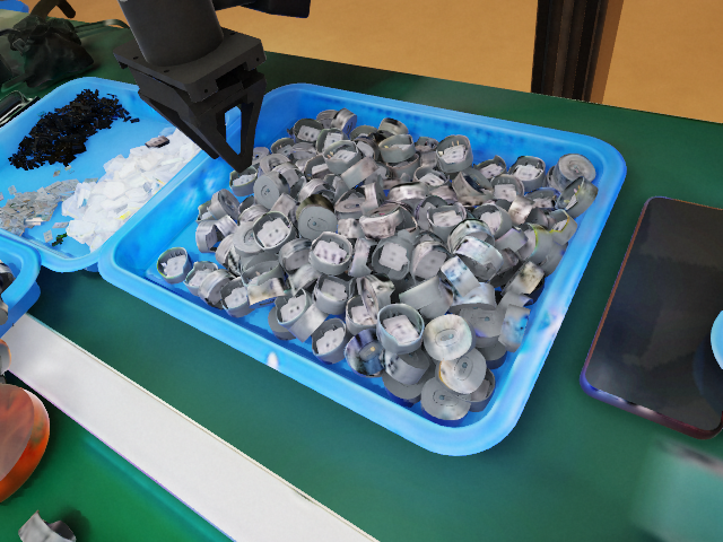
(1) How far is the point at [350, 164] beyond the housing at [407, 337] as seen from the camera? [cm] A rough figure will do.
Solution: 10cm
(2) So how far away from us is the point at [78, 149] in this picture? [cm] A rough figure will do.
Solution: 55cm
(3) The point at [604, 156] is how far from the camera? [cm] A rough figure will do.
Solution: 36cm
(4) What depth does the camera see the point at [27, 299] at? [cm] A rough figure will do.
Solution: 41cm
